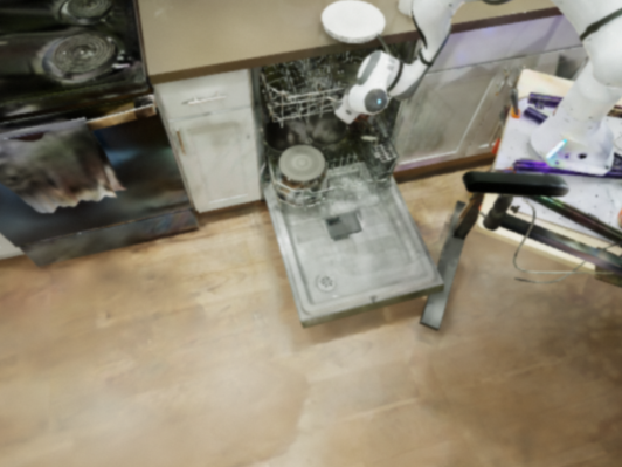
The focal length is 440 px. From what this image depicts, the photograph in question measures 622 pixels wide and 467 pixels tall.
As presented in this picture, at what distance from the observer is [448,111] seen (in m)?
1.931

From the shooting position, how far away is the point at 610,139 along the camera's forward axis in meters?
1.247

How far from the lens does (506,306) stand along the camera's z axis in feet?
6.568

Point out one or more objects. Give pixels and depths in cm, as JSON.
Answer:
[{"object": "white plate", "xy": [351, 14], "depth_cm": 147.4}, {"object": "cabinet door", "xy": [226, 165], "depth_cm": 182.1}]

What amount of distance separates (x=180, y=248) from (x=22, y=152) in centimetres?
85.3

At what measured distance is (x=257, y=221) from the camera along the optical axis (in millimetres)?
2162

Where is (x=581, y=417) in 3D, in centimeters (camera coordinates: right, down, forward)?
(105.3, 71.7, 178.2)

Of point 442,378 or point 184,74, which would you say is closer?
point 184,74

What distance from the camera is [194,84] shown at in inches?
56.36

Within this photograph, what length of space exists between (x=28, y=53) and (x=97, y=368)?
1.196m

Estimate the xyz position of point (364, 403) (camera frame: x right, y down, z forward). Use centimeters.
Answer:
(20.9, 67.2, 176.4)

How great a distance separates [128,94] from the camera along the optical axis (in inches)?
52.81

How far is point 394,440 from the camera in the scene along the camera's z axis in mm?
1702

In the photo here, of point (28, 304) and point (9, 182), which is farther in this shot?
point (28, 304)

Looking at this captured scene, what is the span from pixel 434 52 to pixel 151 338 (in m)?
1.513

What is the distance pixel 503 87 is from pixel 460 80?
0.240 meters

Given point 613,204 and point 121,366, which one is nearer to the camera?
point 613,204

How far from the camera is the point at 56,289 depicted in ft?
6.351
